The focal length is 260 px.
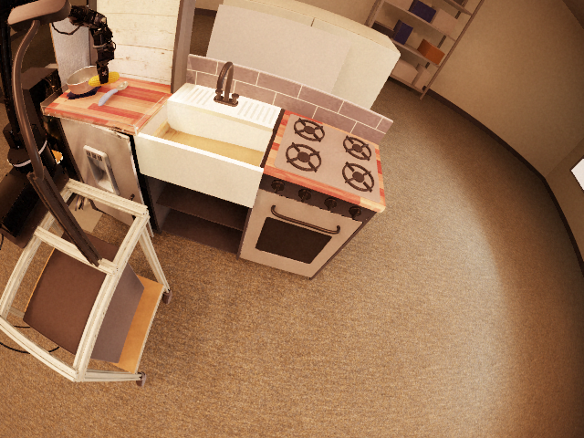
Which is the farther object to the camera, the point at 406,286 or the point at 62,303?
the point at 406,286

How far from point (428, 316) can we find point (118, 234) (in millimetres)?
1443

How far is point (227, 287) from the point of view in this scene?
3.016 ft

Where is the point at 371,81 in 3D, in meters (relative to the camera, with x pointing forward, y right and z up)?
(1.157, 0.407, 0.700)

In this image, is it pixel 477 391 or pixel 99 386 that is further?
pixel 477 391

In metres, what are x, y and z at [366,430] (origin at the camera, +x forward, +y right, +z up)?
(0.730, 0.282, -0.802)

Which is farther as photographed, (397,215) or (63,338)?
(397,215)

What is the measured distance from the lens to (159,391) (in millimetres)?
638

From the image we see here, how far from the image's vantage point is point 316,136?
0.680m

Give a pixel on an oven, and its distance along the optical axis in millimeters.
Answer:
(274, 233), 802 millimeters

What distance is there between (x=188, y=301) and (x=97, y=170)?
55.3cm

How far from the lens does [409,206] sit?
1493 millimetres

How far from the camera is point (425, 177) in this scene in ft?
5.754

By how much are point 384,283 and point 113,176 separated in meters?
1.162

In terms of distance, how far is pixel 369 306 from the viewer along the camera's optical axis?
1042mm

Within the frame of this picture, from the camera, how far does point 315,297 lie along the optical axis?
998 millimetres

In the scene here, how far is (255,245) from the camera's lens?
2.884 ft

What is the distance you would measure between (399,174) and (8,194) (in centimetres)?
188.2
